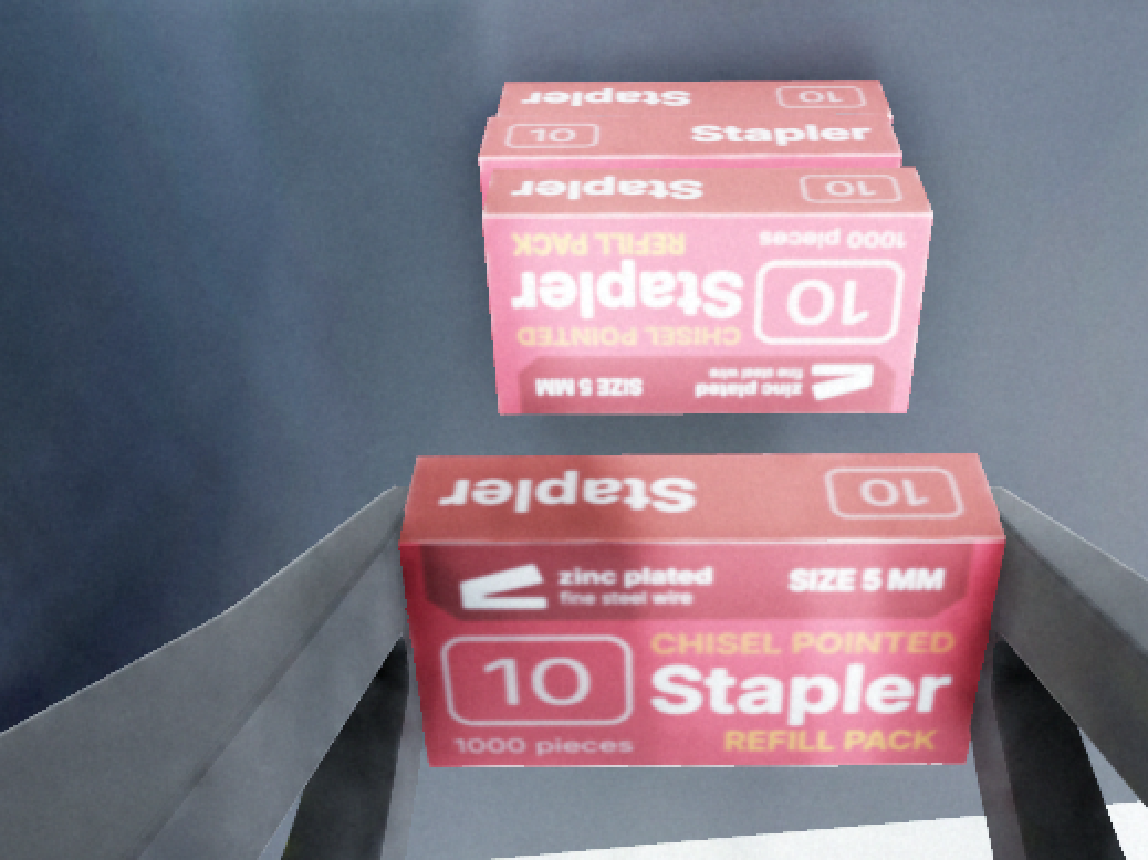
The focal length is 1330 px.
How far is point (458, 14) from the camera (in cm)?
17.6
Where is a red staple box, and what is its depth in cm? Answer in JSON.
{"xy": [571, 589], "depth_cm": 11.3}
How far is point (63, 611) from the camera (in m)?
0.238
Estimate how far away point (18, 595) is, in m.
0.236
